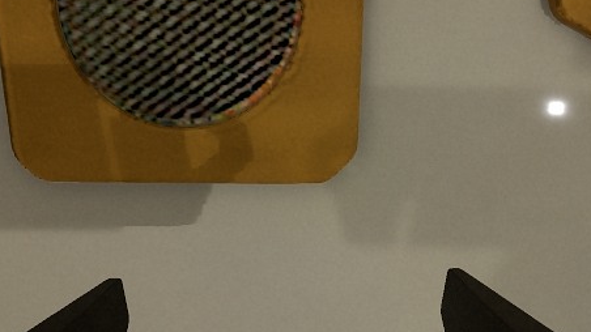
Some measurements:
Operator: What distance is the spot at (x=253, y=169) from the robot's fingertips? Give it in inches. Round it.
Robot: 4
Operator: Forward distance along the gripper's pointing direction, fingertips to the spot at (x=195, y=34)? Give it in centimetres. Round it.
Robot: 10
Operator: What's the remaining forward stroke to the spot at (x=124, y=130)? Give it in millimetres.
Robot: 91
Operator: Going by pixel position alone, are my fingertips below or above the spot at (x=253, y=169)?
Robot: below
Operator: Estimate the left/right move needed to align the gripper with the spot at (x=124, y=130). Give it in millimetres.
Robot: left by 69
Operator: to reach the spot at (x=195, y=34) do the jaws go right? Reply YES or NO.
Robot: NO
